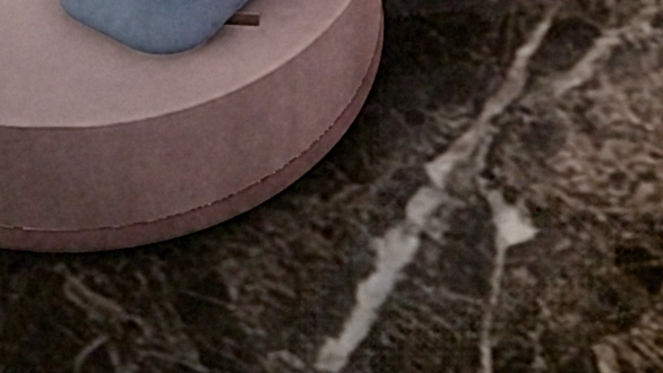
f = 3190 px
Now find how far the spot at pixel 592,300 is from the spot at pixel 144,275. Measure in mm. The direct distance between the spot at pixel 144,275 and the spot at pixel 592,300 works out to 69 mm.
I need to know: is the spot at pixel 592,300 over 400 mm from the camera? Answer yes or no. Yes.
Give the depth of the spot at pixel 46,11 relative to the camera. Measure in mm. Looking through the camera, the spot at pixel 46,11 is about 490 mm away.
